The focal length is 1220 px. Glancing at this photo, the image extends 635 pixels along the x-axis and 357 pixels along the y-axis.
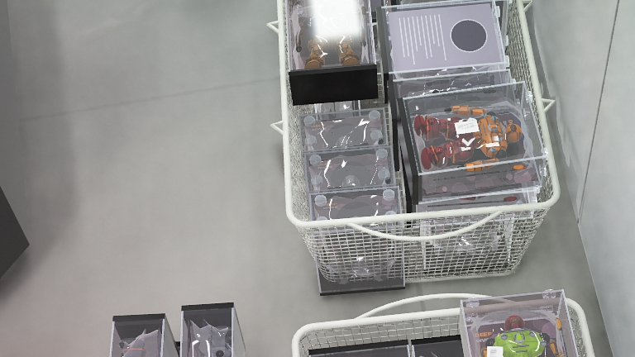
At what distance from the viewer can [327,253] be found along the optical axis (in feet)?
3.73

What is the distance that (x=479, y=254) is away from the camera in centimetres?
116.0

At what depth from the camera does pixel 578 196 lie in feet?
3.60

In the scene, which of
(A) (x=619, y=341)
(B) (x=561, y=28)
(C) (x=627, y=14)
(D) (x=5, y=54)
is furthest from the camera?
(D) (x=5, y=54)

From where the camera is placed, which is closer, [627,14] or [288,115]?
[627,14]

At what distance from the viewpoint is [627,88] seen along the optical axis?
2.894ft

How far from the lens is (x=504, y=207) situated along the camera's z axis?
1.07 metres

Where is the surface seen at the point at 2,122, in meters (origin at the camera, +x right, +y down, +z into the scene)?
(-0.315, -0.056, 1.216)

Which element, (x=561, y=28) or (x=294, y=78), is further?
(x=294, y=78)

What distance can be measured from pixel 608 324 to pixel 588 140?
15.8cm

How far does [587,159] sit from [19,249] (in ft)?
1.83

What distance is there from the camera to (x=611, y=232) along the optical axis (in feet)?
3.24

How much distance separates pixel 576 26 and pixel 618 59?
0.13 m

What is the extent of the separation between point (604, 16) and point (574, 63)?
127mm

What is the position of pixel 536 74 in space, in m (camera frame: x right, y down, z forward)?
(0.207, -0.098, 1.152)

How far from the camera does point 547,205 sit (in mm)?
1069

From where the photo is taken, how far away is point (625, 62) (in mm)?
880

